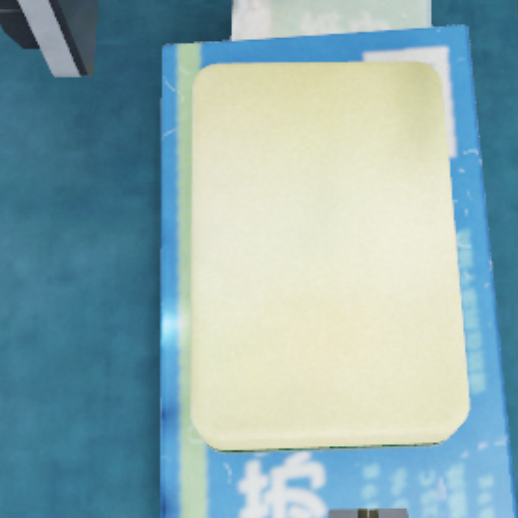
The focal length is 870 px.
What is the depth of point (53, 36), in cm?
15.5
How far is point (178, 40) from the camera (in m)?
0.37
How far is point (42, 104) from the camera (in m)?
0.36
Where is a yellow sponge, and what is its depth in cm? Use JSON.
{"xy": [298, 324], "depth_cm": 23.1}
